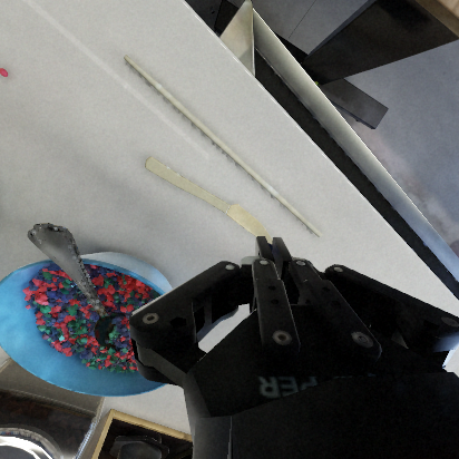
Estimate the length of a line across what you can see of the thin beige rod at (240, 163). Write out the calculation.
Real span ≈ 21.7 cm
Endpoints: (124, 56), (320, 236)
Span in the image = √((320 − 124)² + (236 − 56)²) = 266 px
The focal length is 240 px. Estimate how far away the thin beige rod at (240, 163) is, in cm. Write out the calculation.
Distance = focal length × real span ÷ span in the image = 240 × 21.7 ÷ 266 = 19.6 cm
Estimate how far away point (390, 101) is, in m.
0.939
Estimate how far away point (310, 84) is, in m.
0.231
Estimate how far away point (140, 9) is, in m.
0.164
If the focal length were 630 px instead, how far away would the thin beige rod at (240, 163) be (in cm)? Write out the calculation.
Distance = focal length × real span ÷ span in the image = 630 × 21.7 ÷ 266 = 51.4 cm
